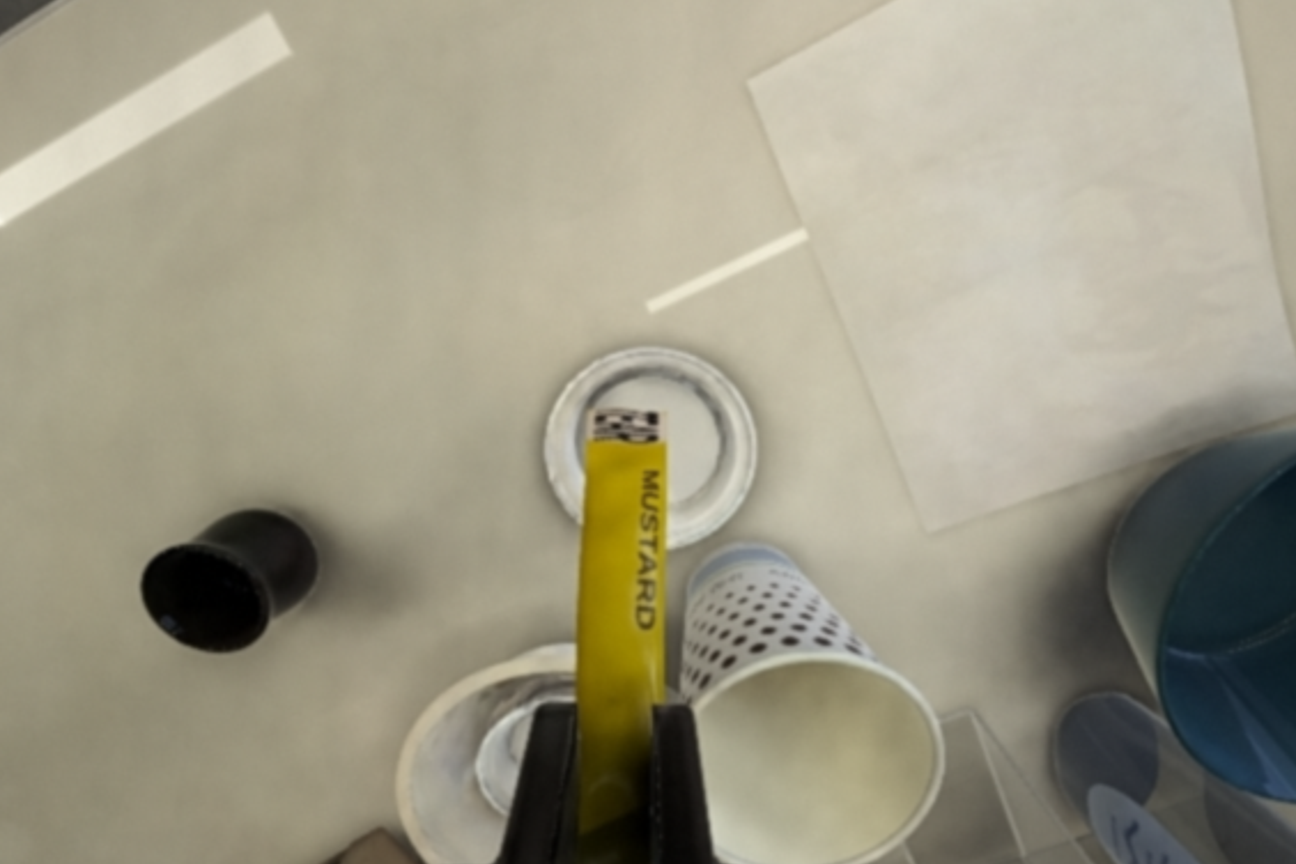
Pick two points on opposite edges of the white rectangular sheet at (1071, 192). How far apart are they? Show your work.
True size ≈ 18.1 cm
Edges: (822, 273), (1254, 133)
Size in pixels = √((1254 − 822)² + (273 − 133)²) = 454 px
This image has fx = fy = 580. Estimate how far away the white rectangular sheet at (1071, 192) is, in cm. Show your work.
Depth = focal length × true size / size in pixels = 580 × 18.1 / 454 = 23.1 cm
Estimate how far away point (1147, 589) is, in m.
0.24
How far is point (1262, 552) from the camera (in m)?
0.29
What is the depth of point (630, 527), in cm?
12.4
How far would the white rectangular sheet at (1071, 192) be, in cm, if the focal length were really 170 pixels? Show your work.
Depth = focal length × true size / size in pixels = 170 × 18.1 / 454 = 6.8 cm
